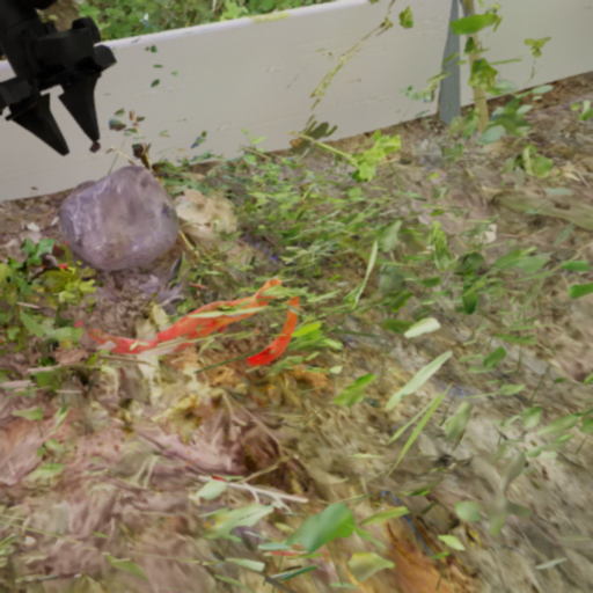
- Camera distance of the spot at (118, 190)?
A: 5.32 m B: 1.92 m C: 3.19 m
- B: 1.92 m
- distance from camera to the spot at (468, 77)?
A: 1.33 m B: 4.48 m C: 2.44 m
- C: 2.44 m
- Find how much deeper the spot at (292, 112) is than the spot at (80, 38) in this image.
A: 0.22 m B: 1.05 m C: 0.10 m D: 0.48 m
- D: 0.48 m
